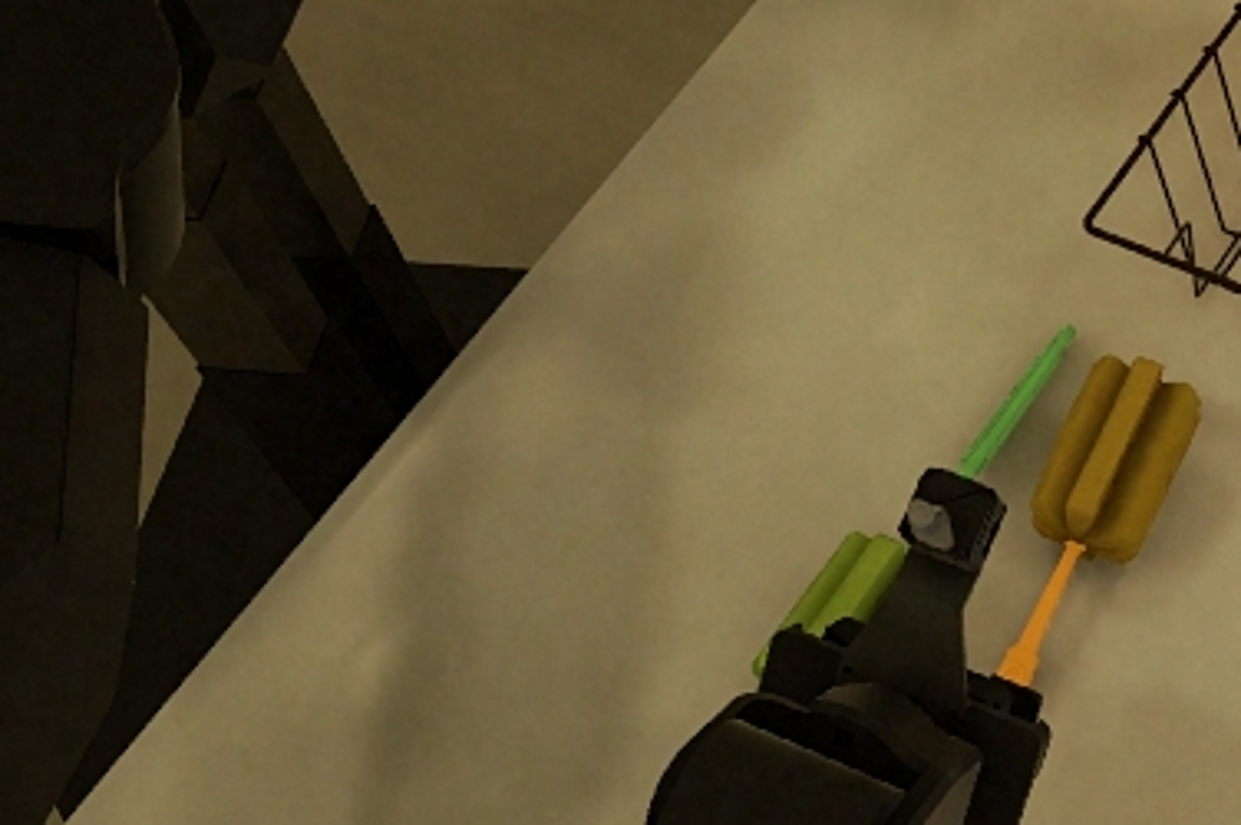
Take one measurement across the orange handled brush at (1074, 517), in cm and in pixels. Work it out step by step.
True size ≈ 5.1 cm
Endpoints: (1033, 498), (1138, 547)
Size in pixels = √((1138 − 1033)² + (547 − 498)²) = 116 px
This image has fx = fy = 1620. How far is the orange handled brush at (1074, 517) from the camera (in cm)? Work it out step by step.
Depth = focal length × true size / size in pixels = 1620 × 5.1 / 116 = 71.2 cm
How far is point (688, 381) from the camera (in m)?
0.831
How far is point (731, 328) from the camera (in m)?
0.843
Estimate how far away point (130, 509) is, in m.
0.612
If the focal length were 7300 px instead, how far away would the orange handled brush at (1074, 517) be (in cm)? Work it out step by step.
Depth = focal length × true size / size in pixels = 7300 × 5.1 / 116 = 320.9 cm
